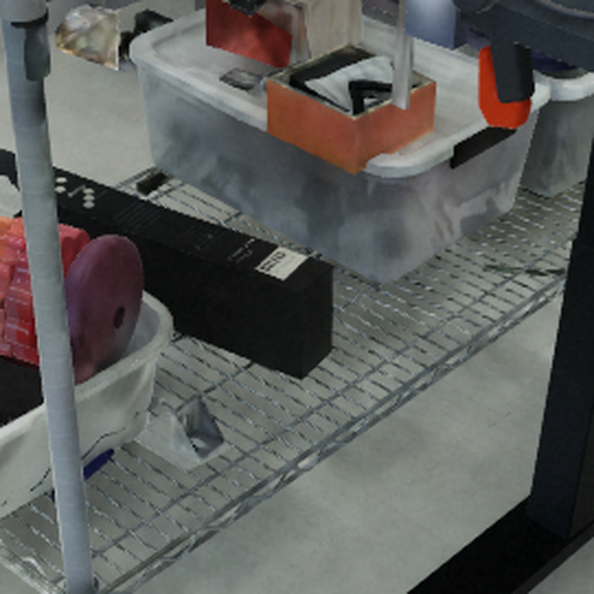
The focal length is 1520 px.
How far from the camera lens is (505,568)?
1435 mm

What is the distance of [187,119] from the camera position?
1.873 meters

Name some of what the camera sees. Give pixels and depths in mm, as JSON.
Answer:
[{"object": "orange tray", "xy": [307, 97], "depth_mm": 1654}]

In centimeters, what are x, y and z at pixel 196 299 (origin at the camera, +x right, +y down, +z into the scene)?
(-10.9, 0.3, 163.8)

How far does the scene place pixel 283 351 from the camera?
1607 millimetres

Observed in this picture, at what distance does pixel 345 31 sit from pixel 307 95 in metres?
0.252

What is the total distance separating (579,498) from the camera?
1448 millimetres

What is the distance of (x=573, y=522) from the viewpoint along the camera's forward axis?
4.797 ft

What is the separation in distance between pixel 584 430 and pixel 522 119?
0.376 metres

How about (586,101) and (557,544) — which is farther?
(586,101)

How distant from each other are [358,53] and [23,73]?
764 mm

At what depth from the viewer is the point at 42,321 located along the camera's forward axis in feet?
3.827

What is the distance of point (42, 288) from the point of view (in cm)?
114.8

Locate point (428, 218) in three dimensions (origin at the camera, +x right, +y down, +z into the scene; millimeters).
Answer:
(149, -89, 1750)

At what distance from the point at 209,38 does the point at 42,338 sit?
74.4cm

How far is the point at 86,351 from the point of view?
1.378 m
